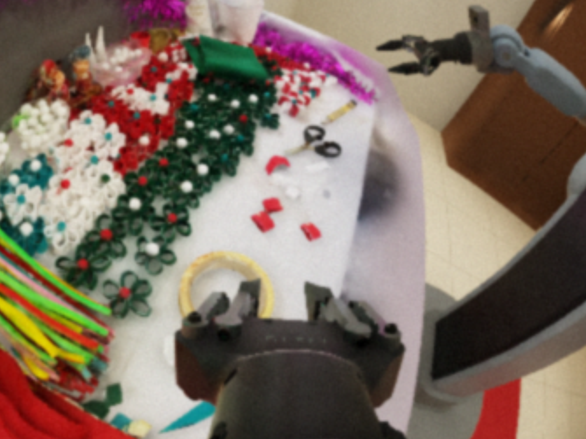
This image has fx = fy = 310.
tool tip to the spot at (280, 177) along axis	202 mm
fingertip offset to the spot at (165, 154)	left 144 mm; up 113 mm; forward 150 mm
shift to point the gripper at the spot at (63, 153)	left 255 mm; up 115 mm
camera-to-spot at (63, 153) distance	316 mm
